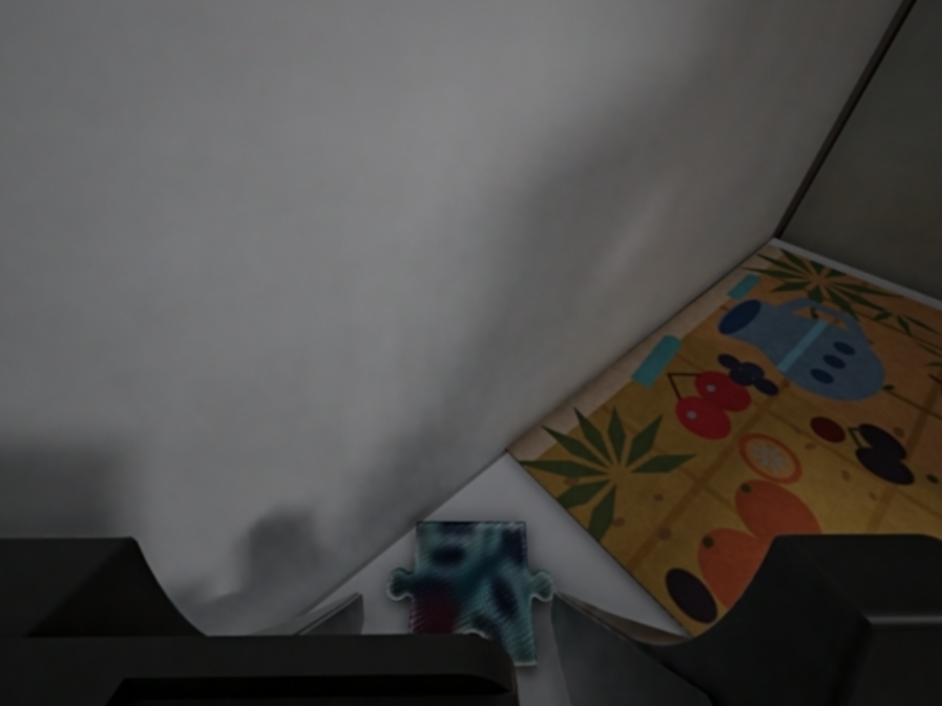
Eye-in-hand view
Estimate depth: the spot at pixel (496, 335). approx. 14.7 cm
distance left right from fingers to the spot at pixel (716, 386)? right 14.6 cm
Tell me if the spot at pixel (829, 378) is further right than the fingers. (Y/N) Y
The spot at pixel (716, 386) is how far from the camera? approx. 23.8 cm
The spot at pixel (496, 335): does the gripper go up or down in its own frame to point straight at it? up
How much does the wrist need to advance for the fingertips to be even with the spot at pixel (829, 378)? approx. 11.4 cm
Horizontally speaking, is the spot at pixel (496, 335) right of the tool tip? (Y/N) Y
